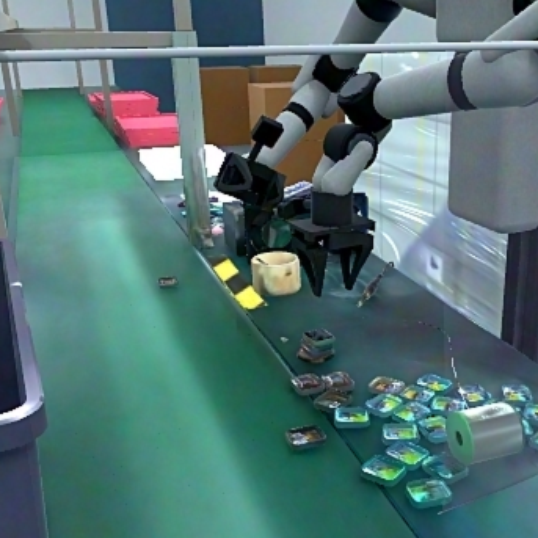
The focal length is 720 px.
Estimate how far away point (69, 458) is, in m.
0.821
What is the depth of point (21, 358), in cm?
51.3
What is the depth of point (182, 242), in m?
1.634
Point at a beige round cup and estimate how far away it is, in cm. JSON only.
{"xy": [279, 267], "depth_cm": 128.0}
